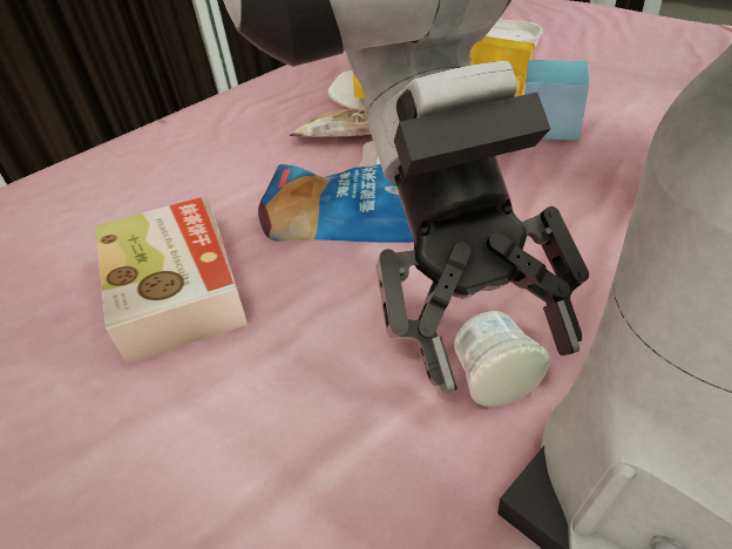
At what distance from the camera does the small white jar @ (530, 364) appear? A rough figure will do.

The small white jar @ (530, 364) sits about 0.37 m away.

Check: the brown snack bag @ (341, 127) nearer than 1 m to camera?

Yes

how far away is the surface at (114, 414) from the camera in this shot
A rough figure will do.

Estimated at 0.42 m.

